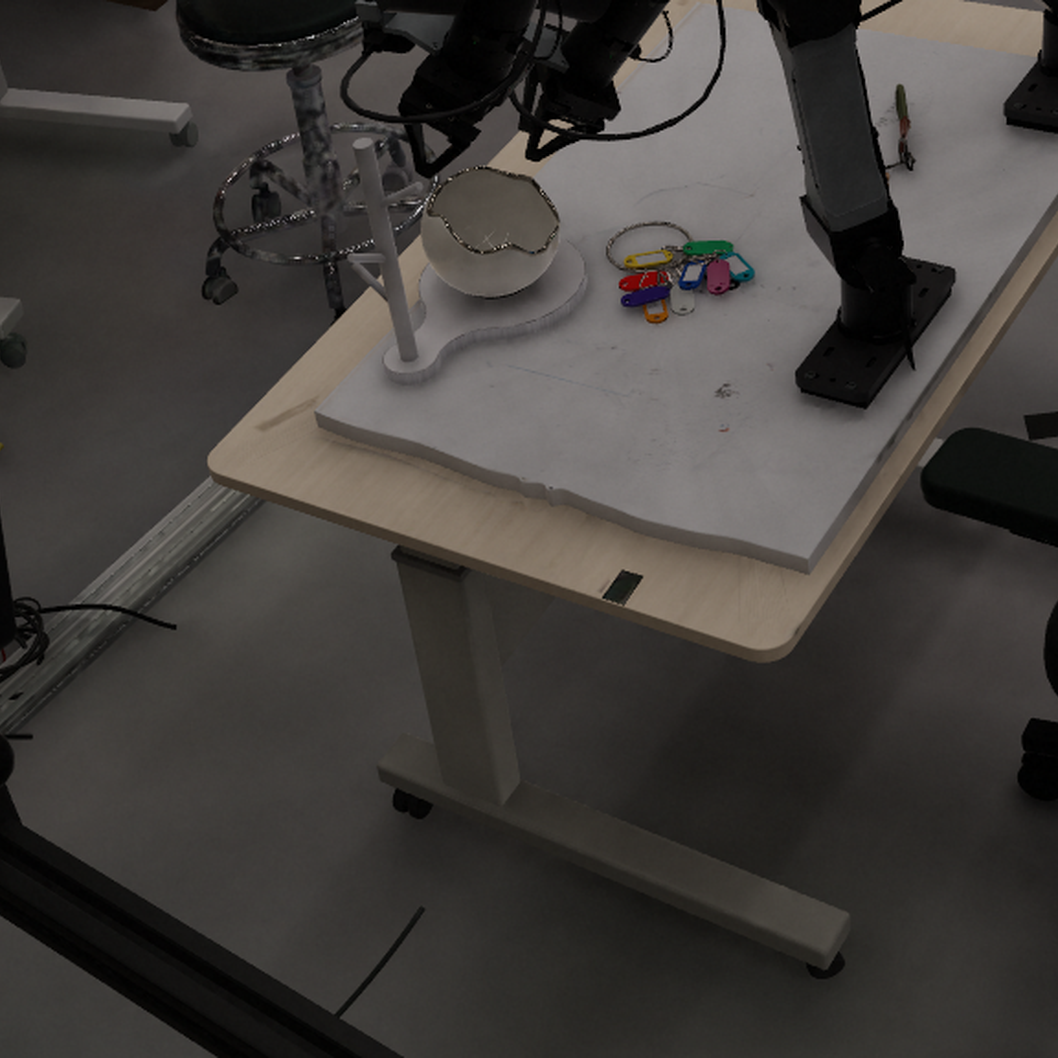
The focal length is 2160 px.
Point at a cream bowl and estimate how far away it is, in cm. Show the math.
Location: (504, 223)
Endpoints: (422, 219), (558, 247)
Size in the image = √((558 - 422)² + (247 - 219)²) = 139 px
Actual size ≈ 13.3 cm
Distance = focal length × actual size / size in the image = 2160 × 13.3 / 139 = 206.7 cm
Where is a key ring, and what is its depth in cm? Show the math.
Location: (697, 256)
Endpoints: (619, 282), (732, 247)
Size in the image = √((732 - 619)² + (282 - 247)²) = 118 px
Actual size ≈ 11.8 cm
Distance = focal length × actual size / size in the image = 2160 × 11.8 / 118 = 216.0 cm
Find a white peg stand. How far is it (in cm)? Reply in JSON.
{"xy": [441, 331], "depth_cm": 209.2}
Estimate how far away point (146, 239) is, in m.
3.514
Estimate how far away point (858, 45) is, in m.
2.349
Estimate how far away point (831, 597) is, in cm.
262.6
